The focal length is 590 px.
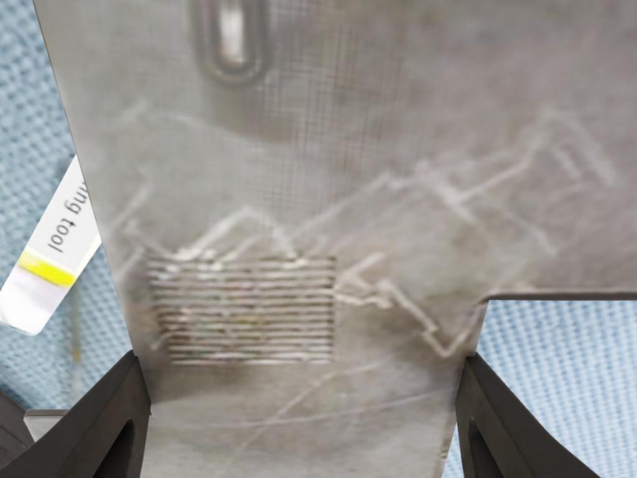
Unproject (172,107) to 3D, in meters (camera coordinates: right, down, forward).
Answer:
(-0.023, -0.021, 0.093)

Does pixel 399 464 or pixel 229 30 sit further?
pixel 399 464

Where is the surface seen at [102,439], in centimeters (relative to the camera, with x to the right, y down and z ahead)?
(-4.0, 3.7, 11.0)

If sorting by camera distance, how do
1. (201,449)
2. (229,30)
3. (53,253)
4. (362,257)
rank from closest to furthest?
(229,30)
(362,257)
(201,449)
(53,253)

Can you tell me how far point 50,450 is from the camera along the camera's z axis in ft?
0.322

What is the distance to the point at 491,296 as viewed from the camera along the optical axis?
0.118 metres

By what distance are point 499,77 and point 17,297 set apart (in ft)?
0.528

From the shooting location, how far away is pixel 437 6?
0.273 ft

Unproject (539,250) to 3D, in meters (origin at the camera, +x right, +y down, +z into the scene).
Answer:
(0.041, 0.002, 0.110)

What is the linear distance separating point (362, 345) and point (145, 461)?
0.235 ft

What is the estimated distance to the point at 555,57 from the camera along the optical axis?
0.088 m

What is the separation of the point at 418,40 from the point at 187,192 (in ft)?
0.151

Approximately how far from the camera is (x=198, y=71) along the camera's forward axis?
8.9 cm

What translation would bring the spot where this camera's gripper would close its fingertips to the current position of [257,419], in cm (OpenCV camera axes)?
(-1.1, 1.4, 0.6)

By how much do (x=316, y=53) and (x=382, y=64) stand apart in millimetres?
10

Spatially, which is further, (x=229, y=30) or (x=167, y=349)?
(x=167, y=349)

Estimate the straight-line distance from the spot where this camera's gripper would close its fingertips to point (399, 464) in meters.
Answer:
0.043

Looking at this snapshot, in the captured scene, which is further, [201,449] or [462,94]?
[201,449]

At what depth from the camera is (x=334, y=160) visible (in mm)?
99

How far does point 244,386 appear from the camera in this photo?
136 millimetres

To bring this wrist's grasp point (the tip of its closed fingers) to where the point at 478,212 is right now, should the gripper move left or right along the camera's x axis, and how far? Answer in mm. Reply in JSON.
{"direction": "right", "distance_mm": 32}

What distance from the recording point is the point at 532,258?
112 mm

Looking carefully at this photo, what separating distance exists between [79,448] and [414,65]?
0.084 m

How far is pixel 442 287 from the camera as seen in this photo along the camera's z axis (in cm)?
11.6

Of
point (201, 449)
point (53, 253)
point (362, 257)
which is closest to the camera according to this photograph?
point (362, 257)

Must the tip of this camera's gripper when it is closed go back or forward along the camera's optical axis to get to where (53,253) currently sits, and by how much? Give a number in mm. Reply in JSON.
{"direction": "forward", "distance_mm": 37}

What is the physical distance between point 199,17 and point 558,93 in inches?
2.18
